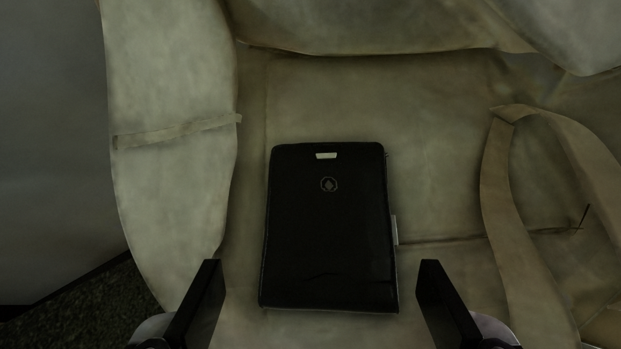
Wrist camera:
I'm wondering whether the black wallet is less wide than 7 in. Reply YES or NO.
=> YES.
